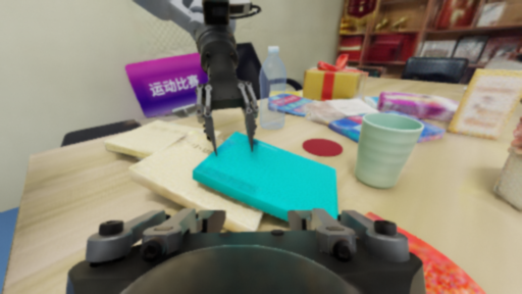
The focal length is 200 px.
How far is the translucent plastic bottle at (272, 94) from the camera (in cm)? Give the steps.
Real span ~ 19.8 cm
Edges: (272, 52), (272, 129)
Apparent span = 129 - 52 = 77 px
Distance = focal length * real span / apparent span = 200 * 19.8 / 77 = 51.4 cm
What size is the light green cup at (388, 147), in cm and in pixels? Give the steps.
Real span ~ 12.7 cm
Edges: (381, 189), (394, 114)
Apparent span = sqrt((394 - 381)**2 + (189 - 114)**2) = 76 px
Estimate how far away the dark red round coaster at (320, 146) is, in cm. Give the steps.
Real span ~ 9.1 cm
Edges: (303, 148), (342, 148)
Apparent span = 342 - 303 = 39 px
Distance = focal length * real span / apparent span = 200 * 9.1 / 39 = 46.7 cm
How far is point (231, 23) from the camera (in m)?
0.39
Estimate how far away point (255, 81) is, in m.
1.81
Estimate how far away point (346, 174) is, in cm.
36.3
